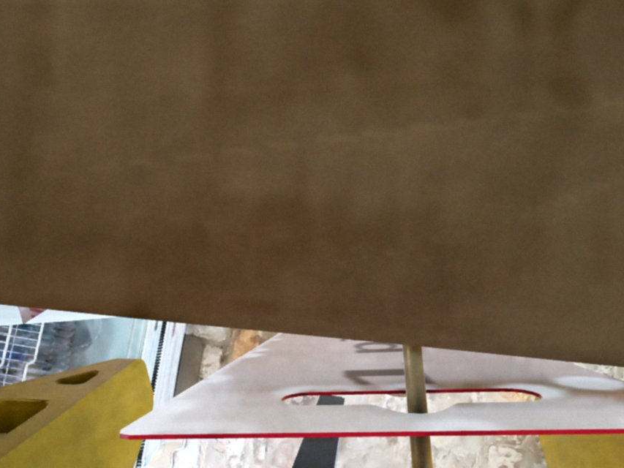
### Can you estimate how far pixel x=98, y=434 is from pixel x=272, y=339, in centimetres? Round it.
around 5cm

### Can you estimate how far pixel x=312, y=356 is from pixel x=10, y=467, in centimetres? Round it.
around 5cm

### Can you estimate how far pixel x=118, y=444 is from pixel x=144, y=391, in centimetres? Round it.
around 1cm

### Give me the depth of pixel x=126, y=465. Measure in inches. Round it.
around 4in

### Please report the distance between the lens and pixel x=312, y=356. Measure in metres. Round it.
around 0.09m

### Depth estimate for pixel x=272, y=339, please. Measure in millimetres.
around 125mm

